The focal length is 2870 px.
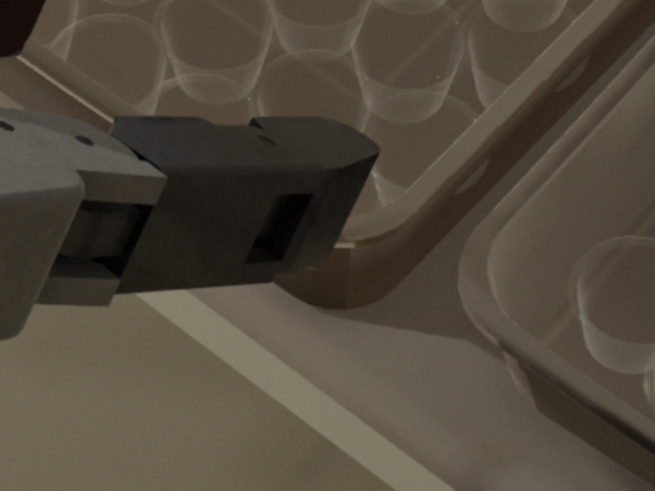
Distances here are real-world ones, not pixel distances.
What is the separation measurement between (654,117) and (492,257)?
9.8 cm

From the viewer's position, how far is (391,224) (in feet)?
3.034

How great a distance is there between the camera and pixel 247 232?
73.2 centimetres

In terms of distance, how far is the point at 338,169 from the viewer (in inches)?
29.83

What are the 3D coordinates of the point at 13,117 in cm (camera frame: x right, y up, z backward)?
(-7.3, 3.0, -66.9)

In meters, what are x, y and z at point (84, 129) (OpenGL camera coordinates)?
(-0.058, 0.028, -0.685)

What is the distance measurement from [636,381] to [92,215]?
1.120 feet

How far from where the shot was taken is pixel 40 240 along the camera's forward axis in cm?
63.1

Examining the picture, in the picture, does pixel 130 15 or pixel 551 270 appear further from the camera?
pixel 130 15

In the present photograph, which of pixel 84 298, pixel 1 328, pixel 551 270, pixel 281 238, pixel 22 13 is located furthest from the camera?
pixel 551 270

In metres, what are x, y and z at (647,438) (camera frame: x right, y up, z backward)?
(0.098, -0.059, -0.884)

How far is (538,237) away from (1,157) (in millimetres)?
350

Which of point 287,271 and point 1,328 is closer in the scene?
point 1,328

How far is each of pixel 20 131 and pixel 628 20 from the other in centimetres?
40.8

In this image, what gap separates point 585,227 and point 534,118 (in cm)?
4.6

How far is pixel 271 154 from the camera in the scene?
73.6cm

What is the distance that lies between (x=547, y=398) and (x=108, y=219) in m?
0.297

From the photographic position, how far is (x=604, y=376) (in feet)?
3.180

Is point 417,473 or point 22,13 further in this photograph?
point 417,473

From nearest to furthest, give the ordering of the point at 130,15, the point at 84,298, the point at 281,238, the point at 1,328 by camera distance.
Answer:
1. the point at 1,328
2. the point at 84,298
3. the point at 281,238
4. the point at 130,15

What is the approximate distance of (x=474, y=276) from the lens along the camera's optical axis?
3.002 feet

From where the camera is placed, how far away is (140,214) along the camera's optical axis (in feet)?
2.254

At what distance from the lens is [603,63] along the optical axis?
3.385ft
